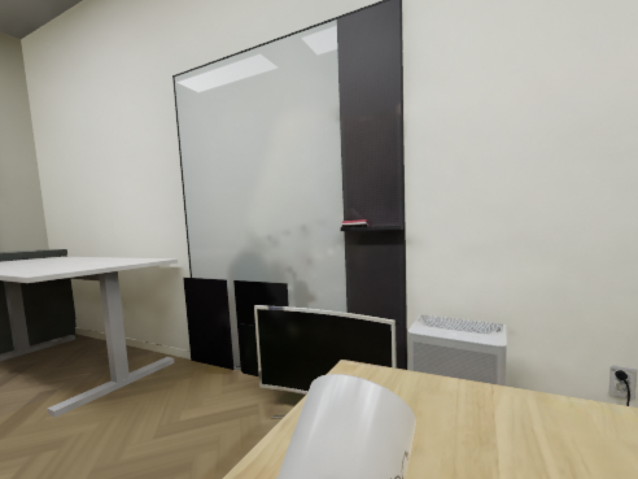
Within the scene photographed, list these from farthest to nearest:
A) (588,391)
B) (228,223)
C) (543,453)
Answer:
(228,223) > (588,391) > (543,453)

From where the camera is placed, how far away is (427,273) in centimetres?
133.6

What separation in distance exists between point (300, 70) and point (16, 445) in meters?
2.178

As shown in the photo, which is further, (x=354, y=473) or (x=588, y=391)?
(x=588, y=391)

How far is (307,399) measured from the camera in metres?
0.209

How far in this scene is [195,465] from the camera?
1.160 meters

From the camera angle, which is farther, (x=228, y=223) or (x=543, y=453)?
(x=228, y=223)

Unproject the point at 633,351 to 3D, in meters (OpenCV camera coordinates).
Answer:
(1.179, 0.425, 0.966)

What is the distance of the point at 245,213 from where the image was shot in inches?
72.79

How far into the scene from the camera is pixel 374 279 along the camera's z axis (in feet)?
4.769

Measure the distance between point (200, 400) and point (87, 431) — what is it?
0.476m

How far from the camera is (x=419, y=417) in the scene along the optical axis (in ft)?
1.103

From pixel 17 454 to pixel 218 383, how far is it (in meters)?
0.822

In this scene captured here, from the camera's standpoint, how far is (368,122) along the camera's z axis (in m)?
1.438

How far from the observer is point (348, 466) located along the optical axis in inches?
6.21

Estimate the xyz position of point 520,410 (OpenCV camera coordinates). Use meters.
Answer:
(0.252, 0.215, 0.329)

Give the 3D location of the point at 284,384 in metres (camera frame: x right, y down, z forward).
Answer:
(-0.153, 0.748, 1.466)

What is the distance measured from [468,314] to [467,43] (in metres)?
1.143

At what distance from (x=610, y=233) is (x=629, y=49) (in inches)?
24.74

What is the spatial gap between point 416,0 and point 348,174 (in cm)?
78.1

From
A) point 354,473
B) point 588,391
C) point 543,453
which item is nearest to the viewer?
point 354,473

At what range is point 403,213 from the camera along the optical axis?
1365 millimetres

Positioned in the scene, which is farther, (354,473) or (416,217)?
(416,217)
